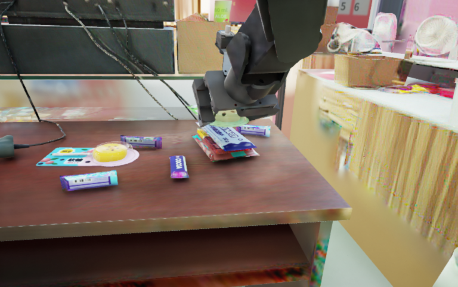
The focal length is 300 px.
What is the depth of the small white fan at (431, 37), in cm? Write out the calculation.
Real size ≈ 22.2 cm
Edges: (430, 62), (432, 14)
Apparent size = √((432 − 430)² + (62 − 14)²) = 48 px
Depth = focal length × real size / apparent size = 300 × 22.2 / 48 = 138.8 cm
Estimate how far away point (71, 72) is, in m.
0.67
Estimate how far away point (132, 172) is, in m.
0.47
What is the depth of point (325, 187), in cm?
45.0
